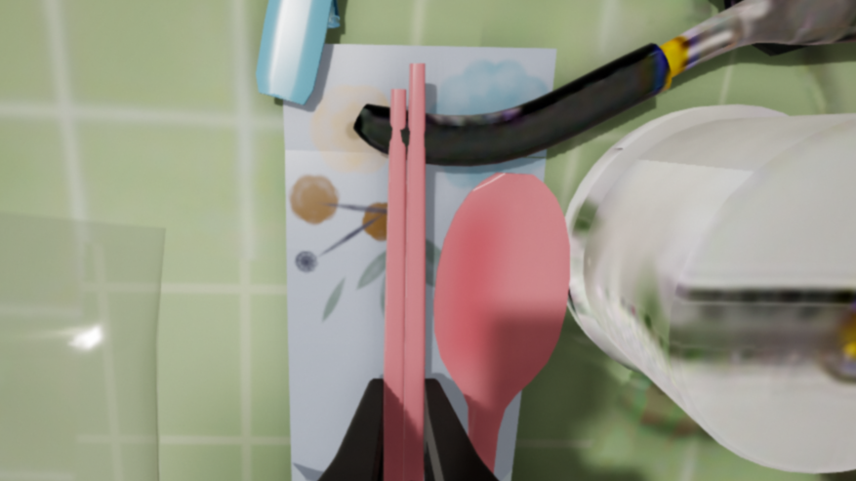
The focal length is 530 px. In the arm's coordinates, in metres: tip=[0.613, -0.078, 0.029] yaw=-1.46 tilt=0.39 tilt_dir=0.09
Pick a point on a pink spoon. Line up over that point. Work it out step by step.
Pink spoon: pixel (527, 263)
Going straight down, the gripper lands at: (403, 384)
Gap right in the picture ≈ 0.030 m
Gap up in the picture ≈ 0.034 m
Picture right, in the arm's axes = (cos(yaw), sin(yaw)) = (cos(-1.46), sin(-1.46)) = (0.111, -0.994)
Picture up, in the arm's axes = (-sin(yaw), cos(yaw)) = (0.994, 0.111)
Move = gap right * picture right + gap up * picture up = 0.030 * (0.111, -0.994) + 0.034 * (0.994, 0.111) = (0.037, -0.026) m
Target = tip + move = (0.613, -0.078) + (0.037, -0.026) = (0.650, -0.104) m
Length of the move = sqrt(0.037^2 + (-0.026)^2) = 0.045 m
Already lined up (within 0.02 m)? 0.045 >= 0.02, so no
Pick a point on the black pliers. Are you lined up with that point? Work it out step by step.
Black pliers: pixel (635, 84)
Going straight down, the gripper lands at: (403, 384)
Gap right in the picture ≈ 0.047 m
Gap up in the picture ≈ 0.074 m
Picture right, in the arm's axes = (cos(yaw), sin(yaw)) = (cos(-1.46), sin(-1.46)) = (0.111, -0.994)
Picture up, in the arm's axes = (-sin(yaw), cos(yaw)) = (0.994, 0.111)
Move = gap right * picture right + gap up * picture up = 0.047 * (0.111, -0.994) + 0.074 * (0.994, 0.111) = (0.079, -0.039) m
Target = tip + move = (0.613, -0.078) + (0.079, -0.039) = (0.692, -0.117) m
Length of the move = sqrt(0.079^2 + (-0.039)^2) = 0.088 m
Lined up (within 0.02 m)? 0.088 >= 0.02, so no
